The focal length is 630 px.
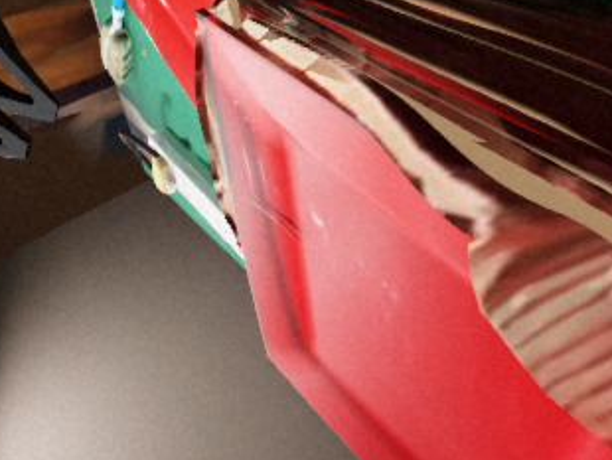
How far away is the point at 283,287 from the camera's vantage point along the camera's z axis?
0.327m

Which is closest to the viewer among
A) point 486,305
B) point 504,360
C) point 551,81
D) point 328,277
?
point 486,305

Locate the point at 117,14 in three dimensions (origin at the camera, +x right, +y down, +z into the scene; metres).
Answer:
(-0.222, -0.240, 0.676)

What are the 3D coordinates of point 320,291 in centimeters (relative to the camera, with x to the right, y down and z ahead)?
(0.7, 2.9, 30.1)

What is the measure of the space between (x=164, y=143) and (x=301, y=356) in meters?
0.422

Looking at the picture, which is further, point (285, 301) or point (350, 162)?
point (285, 301)

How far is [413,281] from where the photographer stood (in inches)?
8.47

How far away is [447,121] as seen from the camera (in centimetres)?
16.1

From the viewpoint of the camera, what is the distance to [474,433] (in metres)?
0.234

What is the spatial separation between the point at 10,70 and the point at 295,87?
0.194 metres

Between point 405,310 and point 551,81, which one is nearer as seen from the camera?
point 551,81

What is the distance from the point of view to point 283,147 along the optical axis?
250 millimetres

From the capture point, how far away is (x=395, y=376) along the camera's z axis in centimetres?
27.4

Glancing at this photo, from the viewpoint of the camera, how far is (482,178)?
5.31 inches

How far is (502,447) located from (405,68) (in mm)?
142

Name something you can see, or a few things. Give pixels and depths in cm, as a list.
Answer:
- cardboard sheet (599, 342): 11.2 cm

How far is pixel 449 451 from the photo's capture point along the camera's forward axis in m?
0.267
